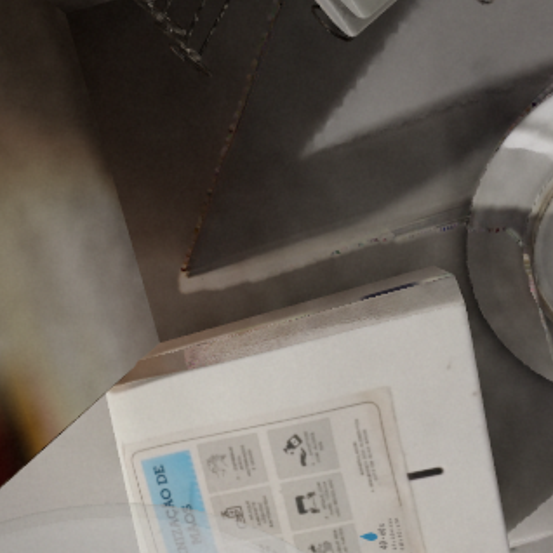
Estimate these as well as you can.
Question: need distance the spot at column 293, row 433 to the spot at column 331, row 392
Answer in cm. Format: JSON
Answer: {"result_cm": 4.4}

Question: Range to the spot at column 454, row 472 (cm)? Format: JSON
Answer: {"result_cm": 56.2}

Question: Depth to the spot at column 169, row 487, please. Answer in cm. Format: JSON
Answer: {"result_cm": 59.1}

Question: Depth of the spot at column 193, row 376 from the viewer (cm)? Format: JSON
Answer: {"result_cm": 58.6}

